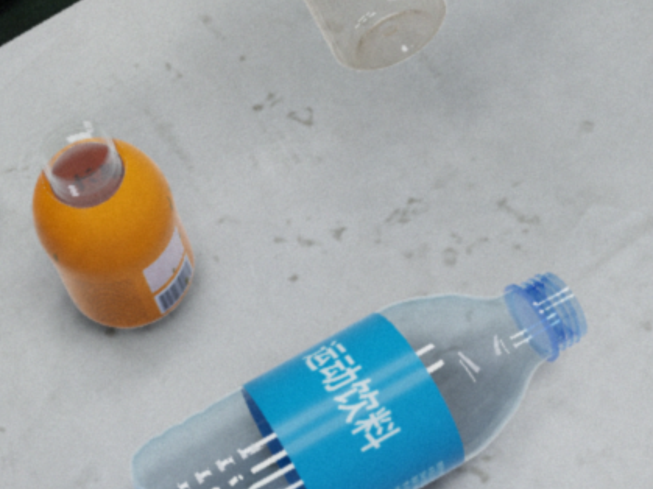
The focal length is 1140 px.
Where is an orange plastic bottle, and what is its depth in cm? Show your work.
Location: (134, 242)
Opposite edges: (45, 252), (171, 189)
Span in the image = sqrt((171 - 45)**2 + (252 - 189)**2) = 141 px
Physical span ~ 6.2 cm
Distance from the camera = focal length * physical span / span in the image = 1140 * 6.2 / 141 = 50.1 cm
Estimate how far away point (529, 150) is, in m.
0.57
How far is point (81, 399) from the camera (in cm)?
55.2
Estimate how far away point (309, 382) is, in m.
0.46
